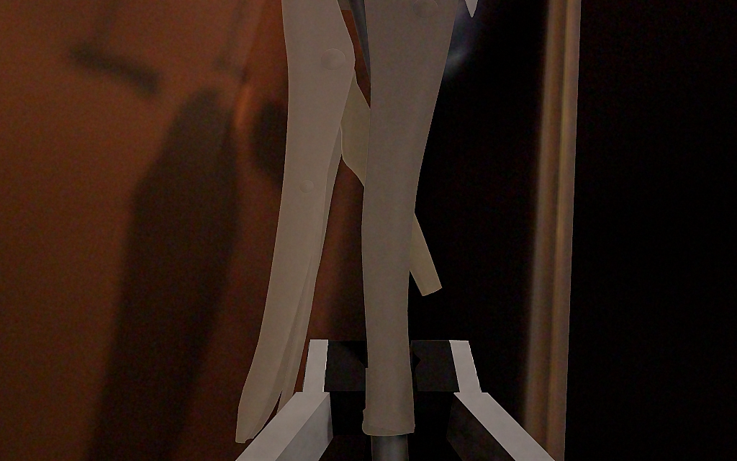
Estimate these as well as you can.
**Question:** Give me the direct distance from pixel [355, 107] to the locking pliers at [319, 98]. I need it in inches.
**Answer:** 0.4 inches

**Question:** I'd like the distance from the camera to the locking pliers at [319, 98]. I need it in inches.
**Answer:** 5.0 inches

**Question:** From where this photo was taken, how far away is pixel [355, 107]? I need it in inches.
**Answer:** 5.1 inches

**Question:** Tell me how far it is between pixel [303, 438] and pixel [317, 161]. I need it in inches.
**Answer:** 2.7 inches

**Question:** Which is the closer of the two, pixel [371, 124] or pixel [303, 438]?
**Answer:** pixel [303, 438]

